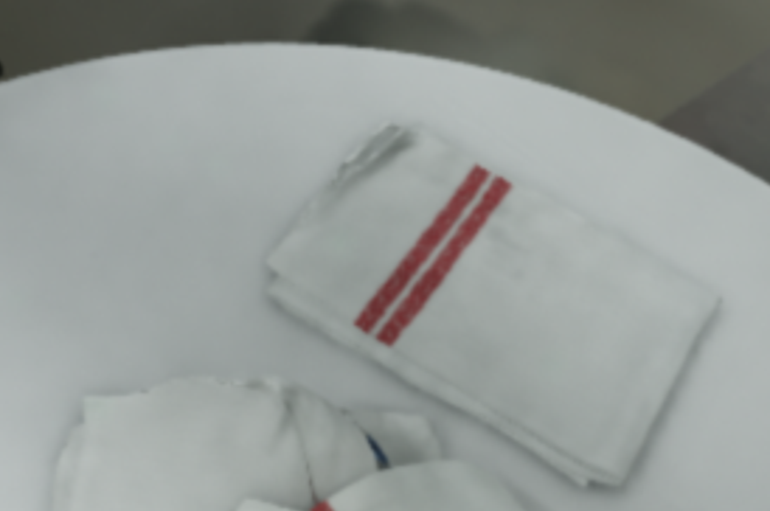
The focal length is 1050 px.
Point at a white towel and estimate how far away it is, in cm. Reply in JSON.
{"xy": [501, 310], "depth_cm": 59.1}
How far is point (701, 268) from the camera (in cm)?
62.2
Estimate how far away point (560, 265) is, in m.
0.607
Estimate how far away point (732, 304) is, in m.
0.613
